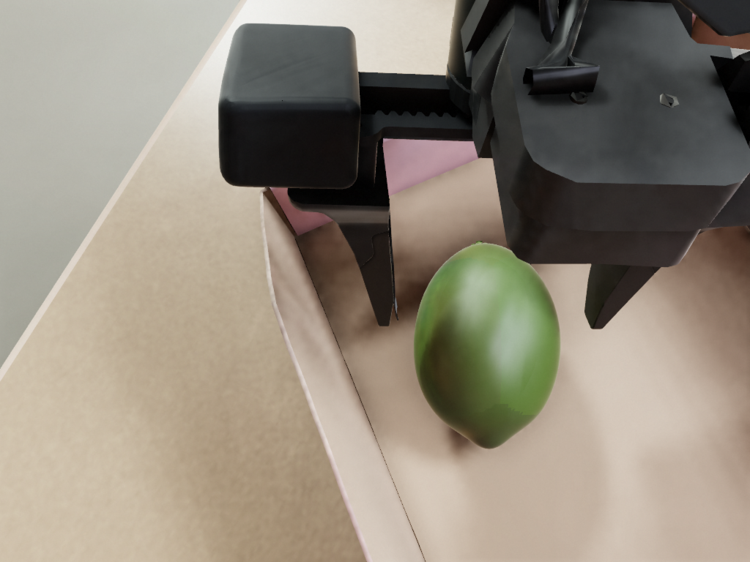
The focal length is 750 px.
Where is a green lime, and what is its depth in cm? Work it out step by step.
Position in the image: (484, 315)
Edges: (438, 416), (536, 271)
Size in pixels = sqrt((536 - 438)^2 + (416 - 271)^2) = 175 px
True size: about 6.8 cm
Distance = focal length * true size / size in pixels = 750 * 6.8 / 175 = 29.1 cm
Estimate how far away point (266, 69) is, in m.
0.207
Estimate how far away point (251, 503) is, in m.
0.325
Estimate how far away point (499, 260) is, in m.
0.290
